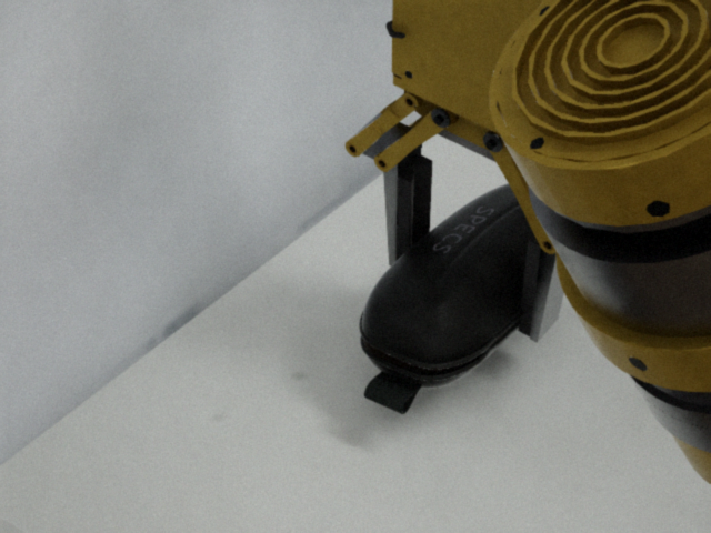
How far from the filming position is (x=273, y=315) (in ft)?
2.756

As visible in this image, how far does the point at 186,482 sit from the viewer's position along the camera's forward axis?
0.735 meters

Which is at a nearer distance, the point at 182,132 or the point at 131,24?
the point at 131,24

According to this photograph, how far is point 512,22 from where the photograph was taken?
632 millimetres

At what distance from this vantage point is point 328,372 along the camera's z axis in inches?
31.50

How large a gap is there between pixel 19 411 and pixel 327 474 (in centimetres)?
15.7

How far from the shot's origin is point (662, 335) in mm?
363

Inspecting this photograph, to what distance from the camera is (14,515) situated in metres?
0.718

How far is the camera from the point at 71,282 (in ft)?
2.438

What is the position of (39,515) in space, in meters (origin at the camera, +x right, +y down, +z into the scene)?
(-0.152, 0.120, 0.718)

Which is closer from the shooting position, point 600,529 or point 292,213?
point 600,529

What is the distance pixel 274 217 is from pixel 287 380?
4.69 inches

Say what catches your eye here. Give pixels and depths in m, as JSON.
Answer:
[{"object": "black glasses case", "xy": [477, 261], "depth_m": 0.750}]

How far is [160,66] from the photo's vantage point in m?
0.740

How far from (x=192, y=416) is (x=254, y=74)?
7.36 inches

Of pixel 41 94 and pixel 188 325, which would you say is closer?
pixel 41 94

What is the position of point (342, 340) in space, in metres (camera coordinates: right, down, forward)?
(-0.007, 0.041, 0.822)

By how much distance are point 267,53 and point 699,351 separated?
0.491 m
